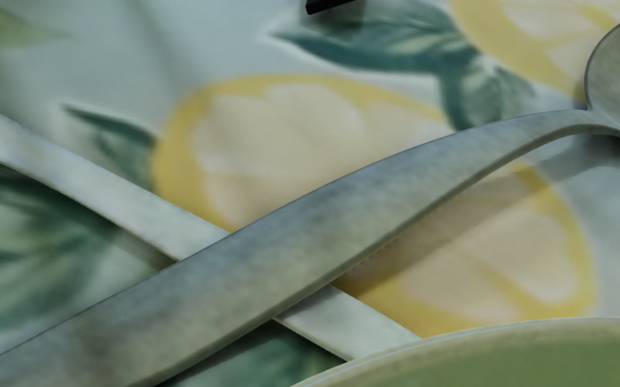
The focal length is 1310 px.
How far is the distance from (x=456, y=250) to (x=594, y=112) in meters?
0.050

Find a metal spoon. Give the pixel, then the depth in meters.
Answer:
[229,295], 0.195 meters

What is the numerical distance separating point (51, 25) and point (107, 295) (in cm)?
7.3

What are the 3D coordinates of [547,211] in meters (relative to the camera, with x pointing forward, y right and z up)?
(0.243, 0.044, -0.003)

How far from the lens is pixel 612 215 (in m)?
0.247

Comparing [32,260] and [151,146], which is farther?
[151,146]

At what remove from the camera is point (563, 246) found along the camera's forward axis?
0.236m

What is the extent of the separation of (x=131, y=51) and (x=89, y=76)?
13 mm

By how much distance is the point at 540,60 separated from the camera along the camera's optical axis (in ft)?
0.934

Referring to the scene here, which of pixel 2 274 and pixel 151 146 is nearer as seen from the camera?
pixel 2 274

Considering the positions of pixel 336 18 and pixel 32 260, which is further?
pixel 336 18

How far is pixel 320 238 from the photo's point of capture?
20.5cm

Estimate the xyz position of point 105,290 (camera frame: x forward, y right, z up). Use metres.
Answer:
(0.200, -0.031, -0.015)

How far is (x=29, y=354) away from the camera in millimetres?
182

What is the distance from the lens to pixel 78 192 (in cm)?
21.0

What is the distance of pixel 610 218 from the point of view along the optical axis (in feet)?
0.808

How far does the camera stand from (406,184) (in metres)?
0.216

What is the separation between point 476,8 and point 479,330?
19.1 cm
